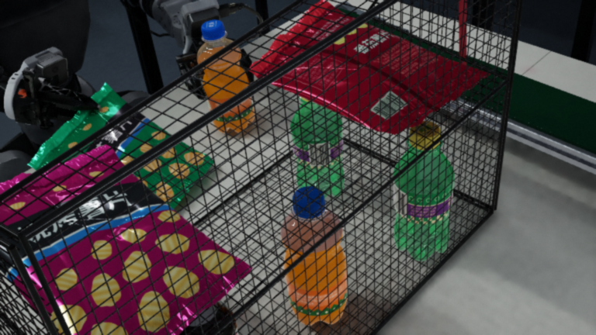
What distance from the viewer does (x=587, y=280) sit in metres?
0.728

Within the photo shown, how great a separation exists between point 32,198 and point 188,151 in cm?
35.5

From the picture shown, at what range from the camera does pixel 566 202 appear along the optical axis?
0.818 m

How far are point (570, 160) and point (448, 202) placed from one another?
0.587 feet

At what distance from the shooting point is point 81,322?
0.469 meters

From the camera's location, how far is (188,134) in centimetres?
39.4

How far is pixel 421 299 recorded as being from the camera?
0.727 meters

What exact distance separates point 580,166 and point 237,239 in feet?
1.286

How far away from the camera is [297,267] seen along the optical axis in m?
0.656

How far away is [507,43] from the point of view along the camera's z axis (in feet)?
3.589

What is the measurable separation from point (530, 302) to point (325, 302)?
21.0cm

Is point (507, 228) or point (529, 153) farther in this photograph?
point (529, 153)

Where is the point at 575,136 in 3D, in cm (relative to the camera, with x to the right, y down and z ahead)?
(31.0, -3.5, 79.6)

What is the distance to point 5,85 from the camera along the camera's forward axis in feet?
2.989

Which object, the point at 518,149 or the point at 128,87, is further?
the point at 128,87

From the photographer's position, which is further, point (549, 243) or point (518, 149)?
point (518, 149)

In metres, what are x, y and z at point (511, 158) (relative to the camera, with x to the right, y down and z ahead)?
(0.265, -0.011, 0.884)
